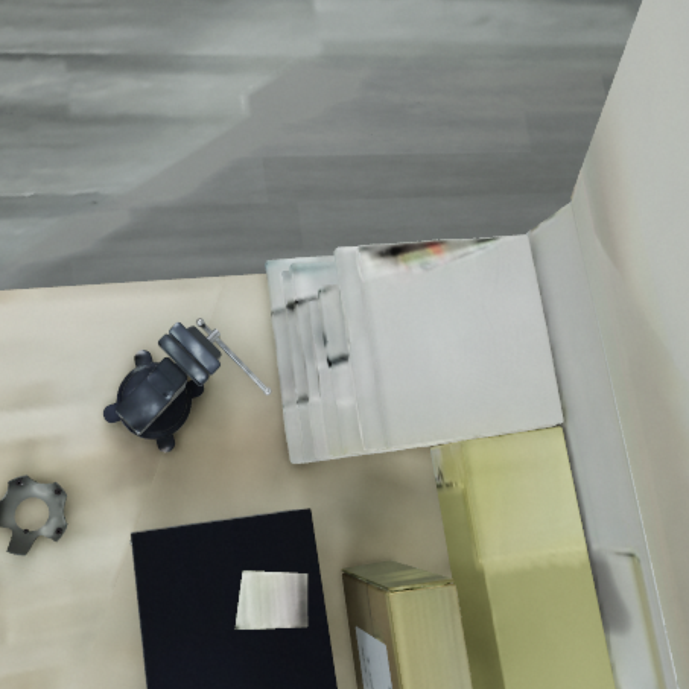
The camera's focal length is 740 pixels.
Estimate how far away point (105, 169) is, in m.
2.165
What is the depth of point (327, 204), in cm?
231.8
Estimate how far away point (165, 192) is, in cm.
219.5
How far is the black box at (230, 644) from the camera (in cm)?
100.5
